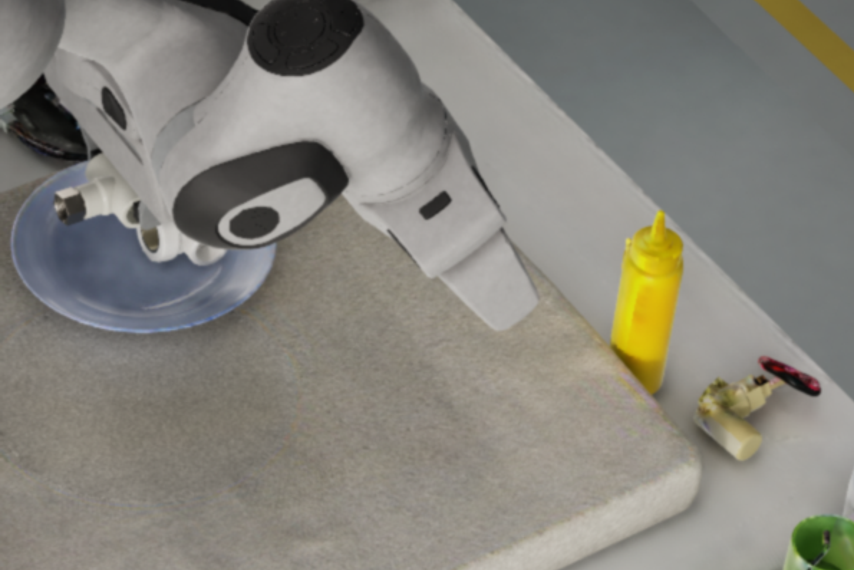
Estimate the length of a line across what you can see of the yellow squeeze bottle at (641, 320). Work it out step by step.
Real size ≈ 4.6 cm
Edge pixels: (614, 315), (673, 326)
Size in pixels = √((673 - 614)² + (326 - 315)²) = 60 px
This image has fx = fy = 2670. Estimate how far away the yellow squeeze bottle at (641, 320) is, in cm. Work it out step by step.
Depth = focal length × real size / size in pixels = 2670 × 4.6 / 60 = 204.7 cm
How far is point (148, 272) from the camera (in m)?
2.065
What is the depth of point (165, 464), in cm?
193.1
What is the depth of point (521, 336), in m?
2.061
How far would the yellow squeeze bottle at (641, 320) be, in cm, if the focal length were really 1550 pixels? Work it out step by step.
Depth = focal length × real size / size in pixels = 1550 × 4.6 / 60 = 118.8 cm
